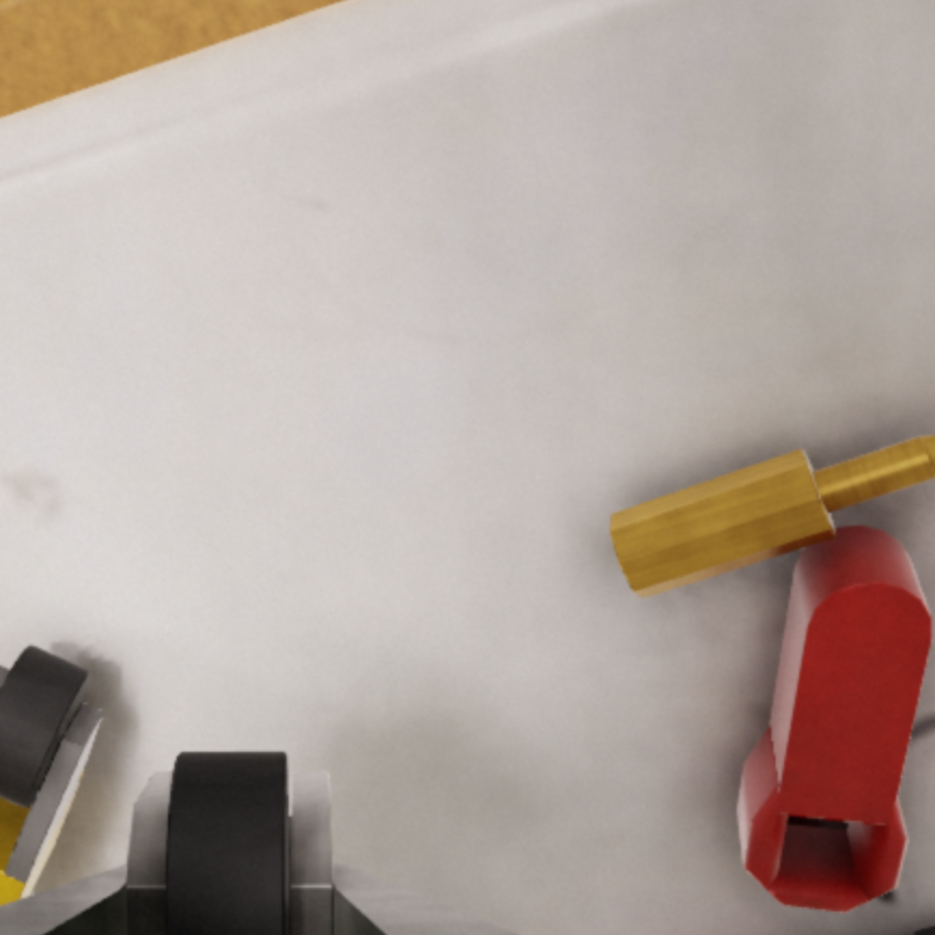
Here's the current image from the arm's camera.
<question>Tell me if the crank is wider than 1.5 in. True or false?</question>
<answer>False.</answer>
<question>the depth at the crank, in inches?</question>
<answer>That's 7.5 in.</answer>
<question>How far back from the lens is the pin, in inches?</question>
<answer>About 7.5 in.</answer>
